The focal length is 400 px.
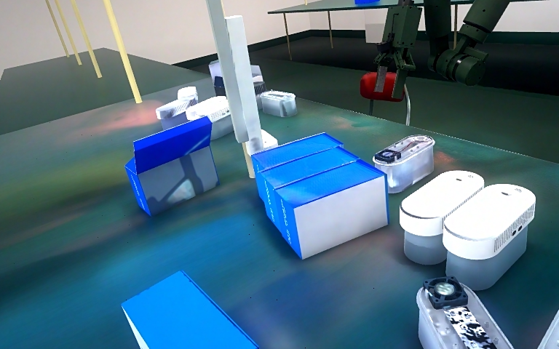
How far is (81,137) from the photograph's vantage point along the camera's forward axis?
153.9 cm

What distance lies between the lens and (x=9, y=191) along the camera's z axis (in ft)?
3.783

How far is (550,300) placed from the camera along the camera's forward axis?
1.671 feet

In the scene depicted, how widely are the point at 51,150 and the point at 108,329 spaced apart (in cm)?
108.8

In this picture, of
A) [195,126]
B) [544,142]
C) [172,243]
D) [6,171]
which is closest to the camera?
[172,243]

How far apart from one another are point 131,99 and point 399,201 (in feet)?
5.364

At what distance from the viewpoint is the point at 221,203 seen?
34.67 inches

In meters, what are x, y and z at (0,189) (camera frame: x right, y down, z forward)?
(-0.826, 0.044, 1.181)

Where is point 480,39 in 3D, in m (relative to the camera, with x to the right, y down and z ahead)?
(0.507, -0.340, 1.006)

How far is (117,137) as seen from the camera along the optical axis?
1460 mm

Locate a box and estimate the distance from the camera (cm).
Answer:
(182, 166), 89.4 cm

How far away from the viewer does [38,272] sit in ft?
2.479

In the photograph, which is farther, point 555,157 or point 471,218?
point 555,157

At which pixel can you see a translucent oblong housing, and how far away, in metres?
[407, 168], 0.796 metres

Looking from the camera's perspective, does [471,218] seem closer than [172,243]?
Yes

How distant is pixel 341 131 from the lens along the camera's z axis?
1.152 metres

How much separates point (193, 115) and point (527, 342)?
1074 mm

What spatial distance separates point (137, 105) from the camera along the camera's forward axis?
187.3 cm

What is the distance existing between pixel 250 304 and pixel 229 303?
33 millimetres
